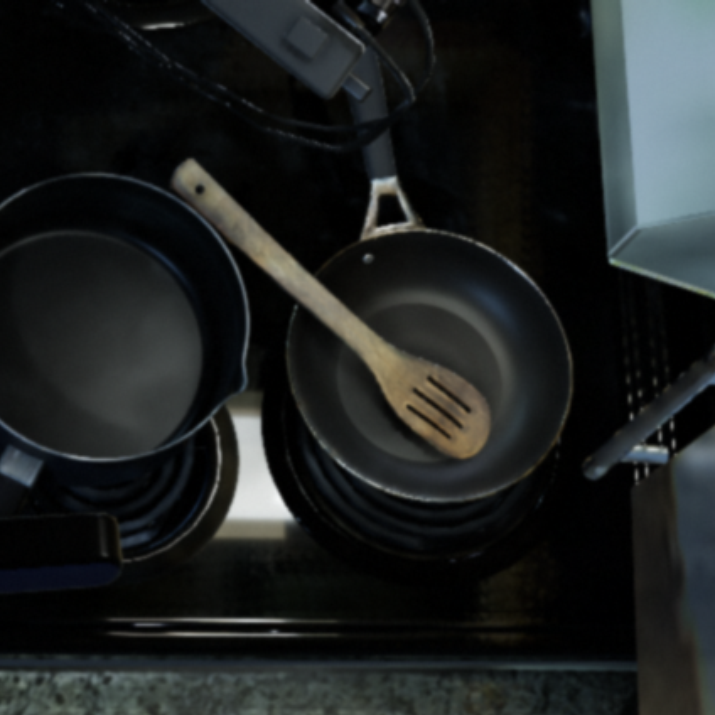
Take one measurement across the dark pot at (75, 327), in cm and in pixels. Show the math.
Real size ≈ 21.7 cm
Opposite edges: (63, 175), (118, 483)
Size in the image = √((118 - 63)² + (483 - 175)²) = 313 px
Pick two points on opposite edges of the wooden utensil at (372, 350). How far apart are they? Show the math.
Real size ≈ 29.6 cm
Opposite edges: (170, 186), (485, 443)
Size in the image = √((485 - 170)² + (443 - 186)²) = 407 px
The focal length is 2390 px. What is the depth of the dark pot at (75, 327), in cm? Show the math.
Depth = focal length × real size / size in the image = 2390 × 21.7 / 313 = 165.7 cm
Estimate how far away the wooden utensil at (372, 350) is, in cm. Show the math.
Depth = focal length × real size / size in the image = 2390 × 29.6 / 407 = 173.8 cm
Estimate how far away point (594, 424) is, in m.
1.822
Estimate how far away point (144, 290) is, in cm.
172.7
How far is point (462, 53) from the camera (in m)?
1.881
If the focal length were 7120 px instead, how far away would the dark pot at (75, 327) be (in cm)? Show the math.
Depth = focal length × real size / size in the image = 7120 × 21.7 / 313 = 493.6 cm
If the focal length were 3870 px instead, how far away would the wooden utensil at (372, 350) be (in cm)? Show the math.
Depth = focal length × real size / size in the image = 3870 × 29.6 / 407 = 281.5 cm
